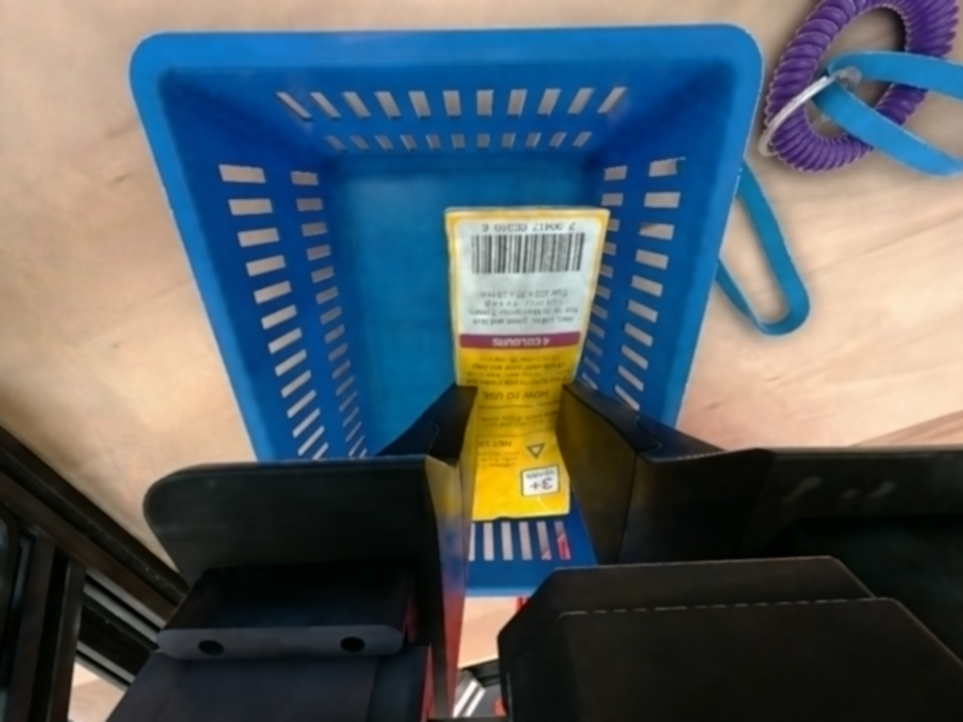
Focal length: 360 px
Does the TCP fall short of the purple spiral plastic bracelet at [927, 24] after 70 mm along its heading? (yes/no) No.
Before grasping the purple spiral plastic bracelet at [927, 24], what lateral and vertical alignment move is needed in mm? right by 115, up by 98
